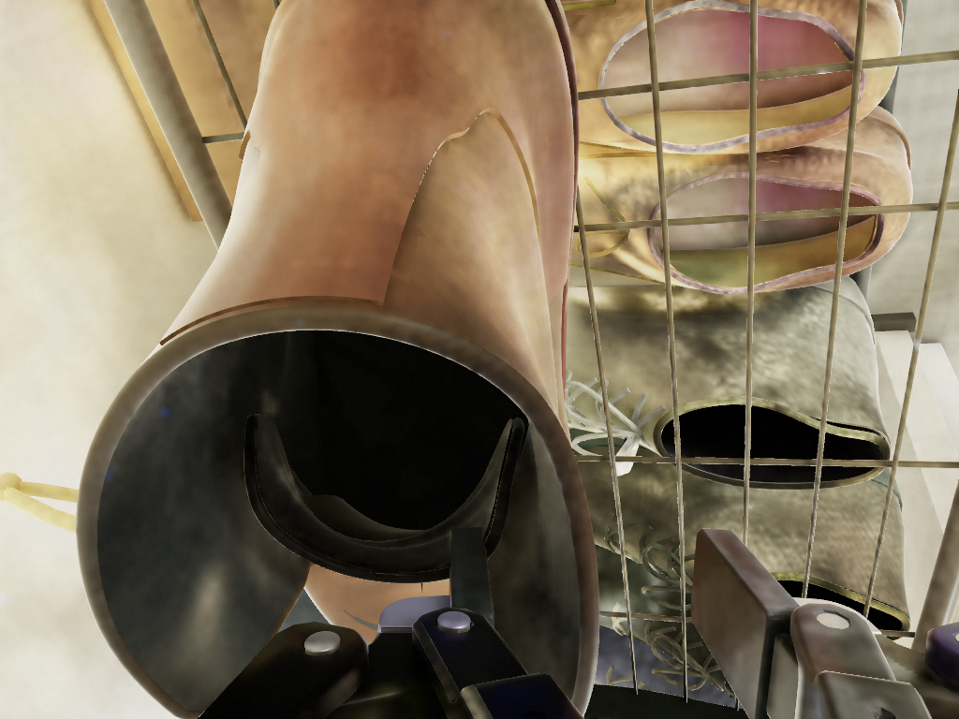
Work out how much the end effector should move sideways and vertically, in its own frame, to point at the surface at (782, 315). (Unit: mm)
166 millimetres right, 20 millimetres up.
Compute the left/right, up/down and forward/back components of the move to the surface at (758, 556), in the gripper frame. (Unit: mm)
168 millimetres right, 138 millimetres down, 300 millimetres forward.
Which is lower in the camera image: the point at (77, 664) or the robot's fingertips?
The point at (77, 664).
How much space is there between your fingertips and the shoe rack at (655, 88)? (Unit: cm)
15.0 centimetres.
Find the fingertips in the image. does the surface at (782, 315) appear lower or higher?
Higher.
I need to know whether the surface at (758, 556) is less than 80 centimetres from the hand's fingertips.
Yes.
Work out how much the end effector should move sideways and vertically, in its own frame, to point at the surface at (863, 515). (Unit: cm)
25.0 centimetres right, 12.2 centimetres down.
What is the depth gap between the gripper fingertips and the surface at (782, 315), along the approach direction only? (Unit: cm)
28.4 centimetres.
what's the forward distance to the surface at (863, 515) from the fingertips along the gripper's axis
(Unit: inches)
12.9 inches.
